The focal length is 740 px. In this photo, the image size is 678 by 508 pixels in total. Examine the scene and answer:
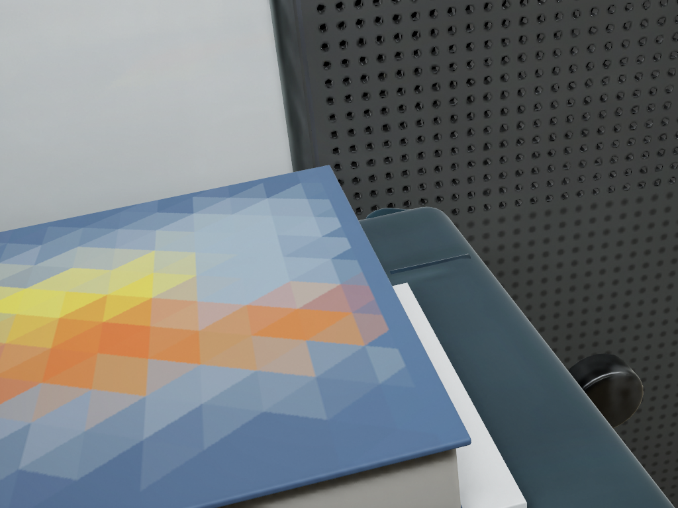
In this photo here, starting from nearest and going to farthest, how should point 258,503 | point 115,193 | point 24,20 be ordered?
point 258,503 → point 24,20 → point 115,193

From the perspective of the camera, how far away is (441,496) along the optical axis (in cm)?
20.2

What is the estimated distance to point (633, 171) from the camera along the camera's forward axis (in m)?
0.459

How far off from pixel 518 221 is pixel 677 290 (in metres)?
0.135

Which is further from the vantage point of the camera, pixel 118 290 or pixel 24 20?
pixel 24 20

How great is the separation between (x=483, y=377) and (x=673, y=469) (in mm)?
404

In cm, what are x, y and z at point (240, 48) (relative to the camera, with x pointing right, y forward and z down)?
(-5.3, 39.5, -10.9)

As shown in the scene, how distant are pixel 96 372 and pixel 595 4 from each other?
0.326 meters

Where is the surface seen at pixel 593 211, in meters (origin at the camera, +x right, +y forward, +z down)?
(0.162, 0.470, -0.027)

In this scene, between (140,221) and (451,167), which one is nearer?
(140,221)

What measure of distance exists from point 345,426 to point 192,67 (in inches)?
10.19

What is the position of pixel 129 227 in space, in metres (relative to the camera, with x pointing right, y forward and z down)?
(-0.094, 0.332, -0.012)

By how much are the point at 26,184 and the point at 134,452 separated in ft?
0.865

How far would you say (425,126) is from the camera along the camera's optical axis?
0.428m

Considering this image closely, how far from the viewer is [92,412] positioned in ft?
0.720

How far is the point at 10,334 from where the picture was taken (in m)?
0.265

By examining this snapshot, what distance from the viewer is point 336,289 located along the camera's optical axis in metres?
0.261

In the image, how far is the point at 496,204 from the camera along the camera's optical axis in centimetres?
45.9

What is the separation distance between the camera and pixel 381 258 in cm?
37.2

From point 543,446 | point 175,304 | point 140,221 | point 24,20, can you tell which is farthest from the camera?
point 24,20

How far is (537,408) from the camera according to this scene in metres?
0.263

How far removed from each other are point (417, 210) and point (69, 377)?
0.229 m

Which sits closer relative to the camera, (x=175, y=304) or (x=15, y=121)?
(x=175, y=304)
